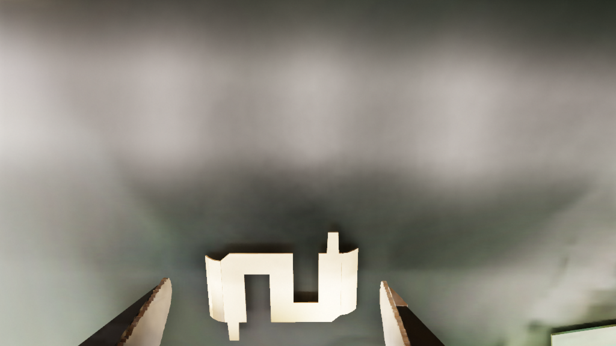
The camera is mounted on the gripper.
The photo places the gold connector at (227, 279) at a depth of 4.0 inches.
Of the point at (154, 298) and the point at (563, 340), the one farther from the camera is the point at (563, 340).
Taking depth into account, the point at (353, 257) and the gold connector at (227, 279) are 0.9 inches apart.
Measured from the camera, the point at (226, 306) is 4.1 inches away.
